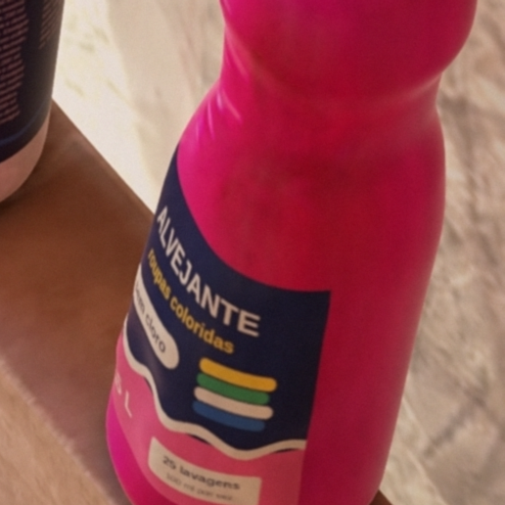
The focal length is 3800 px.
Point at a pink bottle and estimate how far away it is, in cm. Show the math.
Pixel: (264, 232)
Endpoints: (149, 231), (425, 297)
Size in the image = √((425 - 149)² + (297 - 231)²) = 284 px
Actual size ≈ 10.0 cm
Distance = focal length × actual size / size in the image = 3800 × 10.0 / 284 = 133.8 cm
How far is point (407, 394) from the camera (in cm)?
241.3
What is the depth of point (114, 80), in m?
2.663
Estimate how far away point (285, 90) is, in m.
1.250
